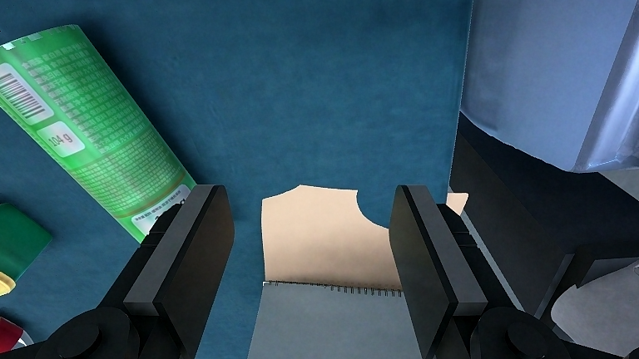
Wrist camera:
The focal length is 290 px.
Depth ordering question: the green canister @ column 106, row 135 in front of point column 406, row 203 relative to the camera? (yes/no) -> no
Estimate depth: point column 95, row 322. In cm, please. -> roughly 4.6 cm
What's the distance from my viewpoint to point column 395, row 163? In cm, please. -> roughly 26.6 cm
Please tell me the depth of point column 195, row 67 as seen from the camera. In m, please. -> roughly 0.221 m
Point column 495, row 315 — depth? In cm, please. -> roughly 4.7 cm
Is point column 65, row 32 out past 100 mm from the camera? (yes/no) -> yes
